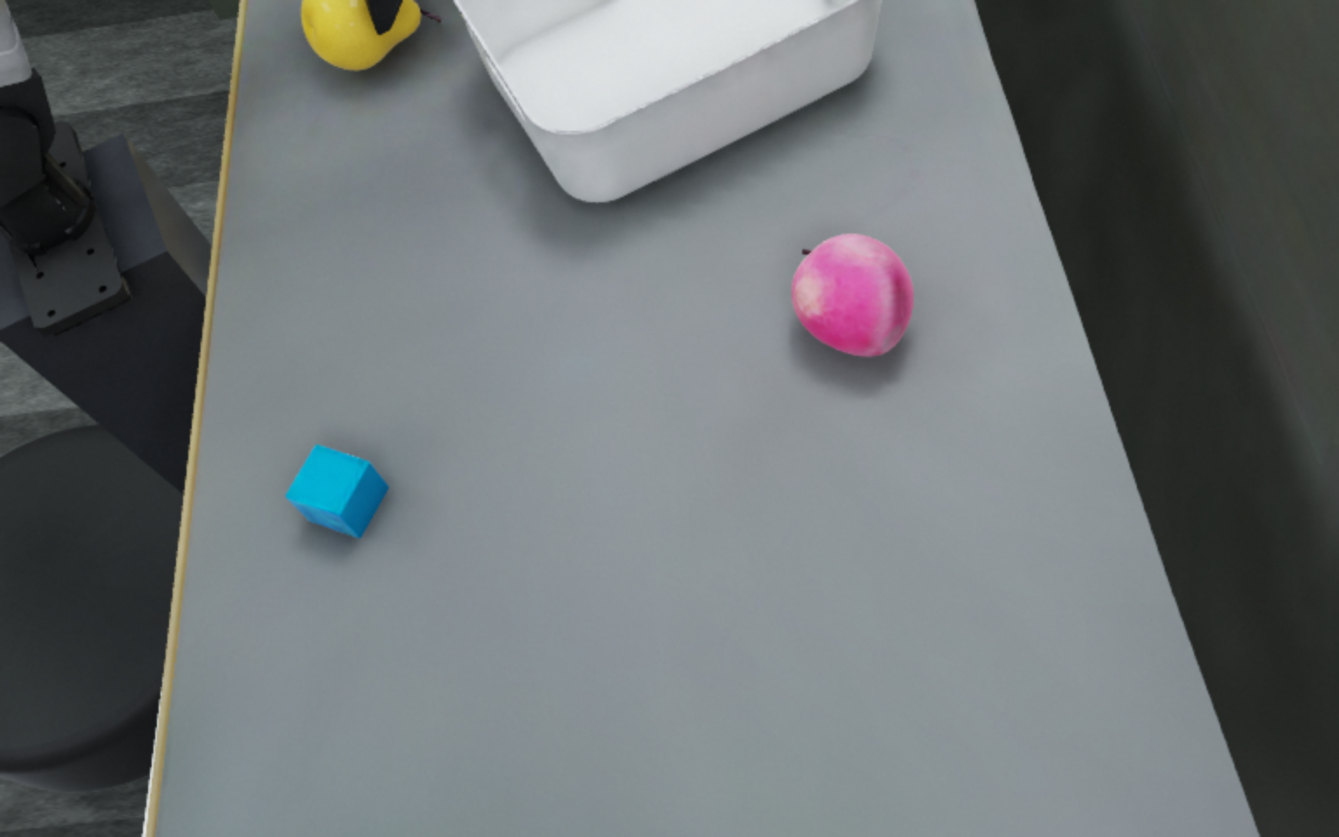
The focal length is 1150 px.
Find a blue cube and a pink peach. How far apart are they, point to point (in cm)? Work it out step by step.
Blue cube: at (340, 501), depth ≈ 70.8 cm
Pink peach: at (872, 285), depth ≈ 70.3 cm
Difference across the image ≈ 35.1 cm
Depth difference = 70.8 - 70.3 = 0.5 cm
Total distance = √(difference across the image² + depth difference²) = √(35.1² + 0.5²) = 35.1 cm
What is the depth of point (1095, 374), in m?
0.729
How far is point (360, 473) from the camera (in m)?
0.716
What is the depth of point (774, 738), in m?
0.647
